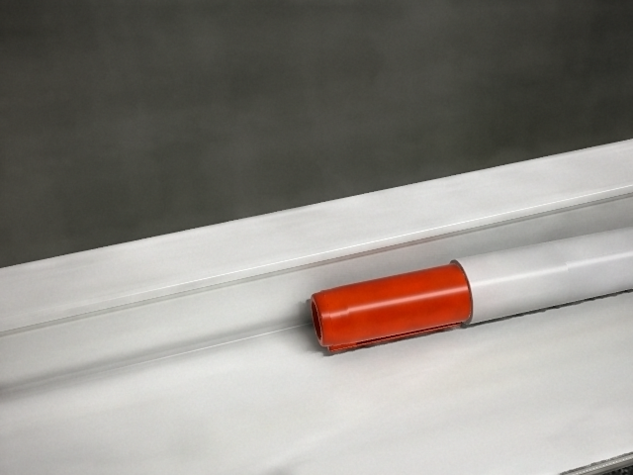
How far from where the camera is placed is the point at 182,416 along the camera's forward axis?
191 mm

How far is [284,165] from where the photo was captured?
54.6cm

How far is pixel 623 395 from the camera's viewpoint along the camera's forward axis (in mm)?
189

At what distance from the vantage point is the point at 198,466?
0.178 m

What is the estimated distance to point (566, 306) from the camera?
217mm

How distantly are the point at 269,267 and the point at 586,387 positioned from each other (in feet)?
0.301

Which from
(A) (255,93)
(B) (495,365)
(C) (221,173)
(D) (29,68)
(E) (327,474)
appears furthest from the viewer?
(C) (221,173)

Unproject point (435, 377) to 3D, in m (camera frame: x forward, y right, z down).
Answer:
(0.197, 0.033, 0.039)

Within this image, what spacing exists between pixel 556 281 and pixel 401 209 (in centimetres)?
4.9

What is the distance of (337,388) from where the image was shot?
0.196 metres

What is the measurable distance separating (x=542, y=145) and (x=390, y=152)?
14.1cm

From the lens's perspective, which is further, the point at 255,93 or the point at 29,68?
the point at 255,93

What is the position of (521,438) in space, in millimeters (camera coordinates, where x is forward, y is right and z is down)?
(180, 52, 51)

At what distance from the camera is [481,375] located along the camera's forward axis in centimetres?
19.7

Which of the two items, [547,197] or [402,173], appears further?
[402,173]

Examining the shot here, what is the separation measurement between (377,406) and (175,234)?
0.252ft

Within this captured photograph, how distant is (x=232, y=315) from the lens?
20.6 cm
